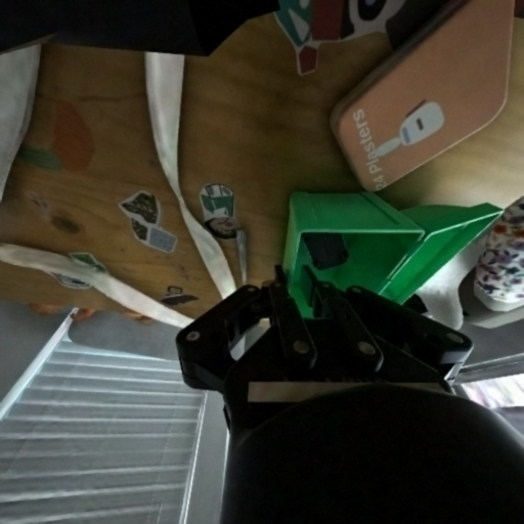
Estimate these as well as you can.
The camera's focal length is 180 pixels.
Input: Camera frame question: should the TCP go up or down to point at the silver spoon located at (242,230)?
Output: Nudge it up.
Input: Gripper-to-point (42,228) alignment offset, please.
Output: Approximately 24.6 centimetres left and 3.8 centimetres up.
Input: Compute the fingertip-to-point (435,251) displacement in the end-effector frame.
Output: To get to point (435,251): 13.6 centimetres right, 2.0 centimetres up and 0.7 centimetres forward.
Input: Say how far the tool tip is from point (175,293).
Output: Around 18.4 centimetres, I'd say.
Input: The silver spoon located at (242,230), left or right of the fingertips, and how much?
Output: Roughly 4.6 centimetres left.
